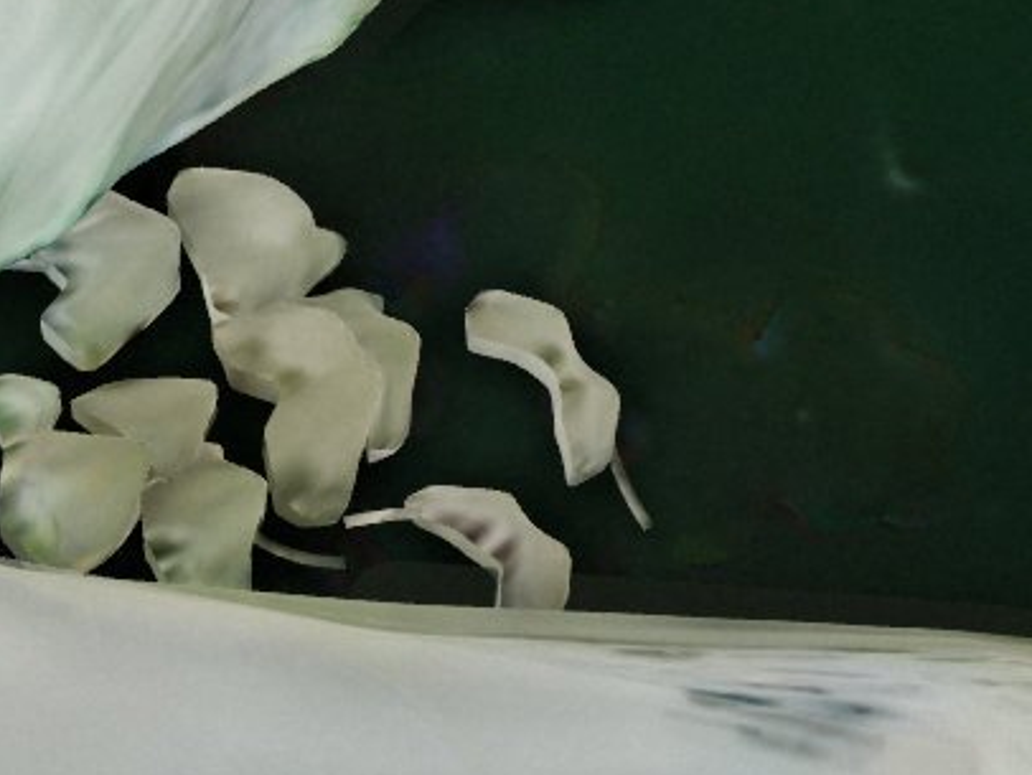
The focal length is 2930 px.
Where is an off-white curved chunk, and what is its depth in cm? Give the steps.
Location: (252, 265)
Endpoints: (188, 255), (307, 208)
Apparent size = sqrt((307 - 188)^2 + (255 - 208)^2) = 128 px
True size ≈ 2.2 cm
Depth = focal length * true size / apparent size = 2930 * 2.2 / 128 = 50.4 cm
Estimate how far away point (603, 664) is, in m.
0.446
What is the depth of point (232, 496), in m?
0.466
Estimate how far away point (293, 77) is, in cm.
51.3
